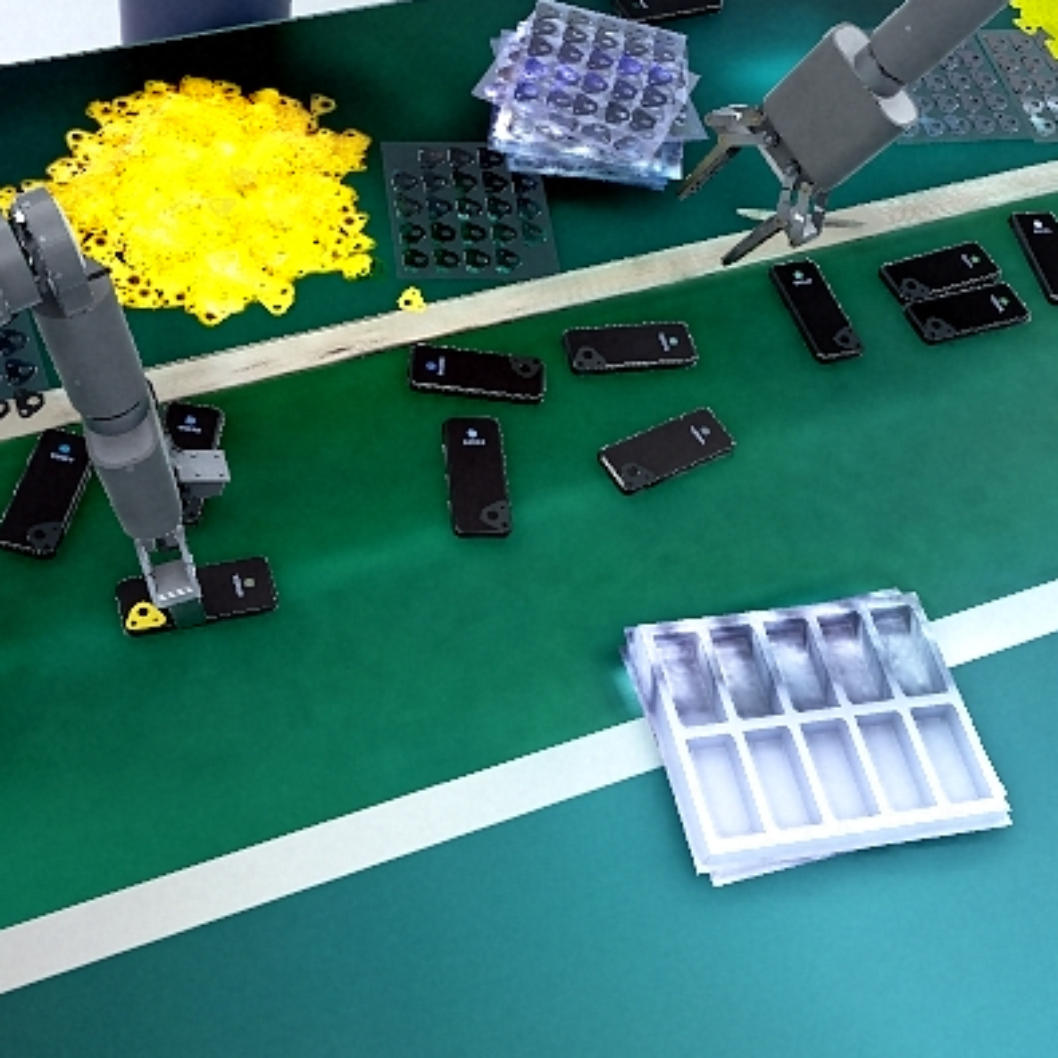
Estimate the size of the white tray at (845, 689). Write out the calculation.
Real size ~ 22.9 cm
Edge pixels: (661, 750), (963, 703)
Size in the image = sqrt((963 - 661)**2 + (750 - 703)**2) = 306 px
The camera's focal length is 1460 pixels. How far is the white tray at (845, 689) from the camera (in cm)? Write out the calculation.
Depth = focal length * real size / size in the image = 1460 * 22.9 / 306 = 109.3 cm
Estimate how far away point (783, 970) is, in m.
0.972
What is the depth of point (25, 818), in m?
0.975
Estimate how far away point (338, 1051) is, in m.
0.913
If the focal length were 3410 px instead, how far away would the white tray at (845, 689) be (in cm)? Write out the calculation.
Depth = focal length * real size / size in the image = 3410 * 22.9 / 306 = 255.2 cm
